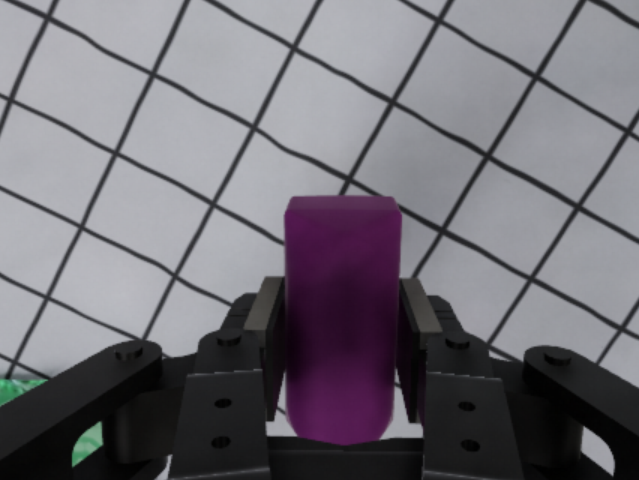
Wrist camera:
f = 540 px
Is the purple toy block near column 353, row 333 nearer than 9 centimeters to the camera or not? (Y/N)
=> N.
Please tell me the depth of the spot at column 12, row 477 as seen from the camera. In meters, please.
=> 0.082
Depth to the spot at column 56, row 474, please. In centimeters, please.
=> 8.9
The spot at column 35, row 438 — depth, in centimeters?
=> 8.4
